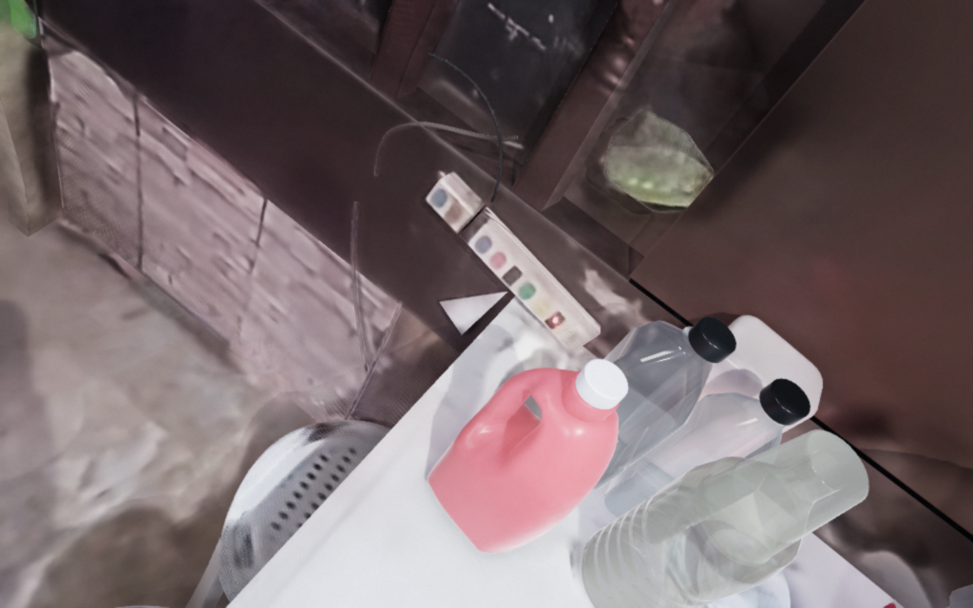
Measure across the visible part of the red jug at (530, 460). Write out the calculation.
Actual size ≈ 12.3 cm
Opposite edges: (477, 412), (579, 504)
Apparent size = √((579 - 477)² + (504 - 412)²) = 137 px
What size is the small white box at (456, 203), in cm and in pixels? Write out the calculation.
Actual size ≈ 6.5 cm
Opposite edges: (437, 183), (472, 219)
Apparent size = √((472 - 437)² + (219 - 183)²) = 50 px
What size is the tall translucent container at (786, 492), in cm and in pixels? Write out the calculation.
Actual size ≈ 9.2 cm
Opposite edges: (746, 515), (853, 450)
Apparent size = √((853 - 746)² + (515 - 450)²) = 125 px
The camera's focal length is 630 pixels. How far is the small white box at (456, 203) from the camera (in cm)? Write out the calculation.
Distance from the camera = focal length · actual size / apparent size = 630 · 6.5 / 50 = 81.9 cm
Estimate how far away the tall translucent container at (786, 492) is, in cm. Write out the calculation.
Distance from the camera = focal length · actual size / apparent size = 630 · 9.2 / 125 = 46.4 cm
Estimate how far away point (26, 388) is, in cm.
123.1
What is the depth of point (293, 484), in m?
0.89
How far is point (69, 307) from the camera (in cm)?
136.0
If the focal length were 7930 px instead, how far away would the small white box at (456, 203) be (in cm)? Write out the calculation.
Distance from the camera = focal length · actual size / apparent size = 7930 · 6.5 / 50 = 1030.9 cm
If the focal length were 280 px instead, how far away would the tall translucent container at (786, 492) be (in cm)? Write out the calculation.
Distance from the camera = focal length · actual size / apparent size = 280 · 9.2 / 125 = 20.6 cm
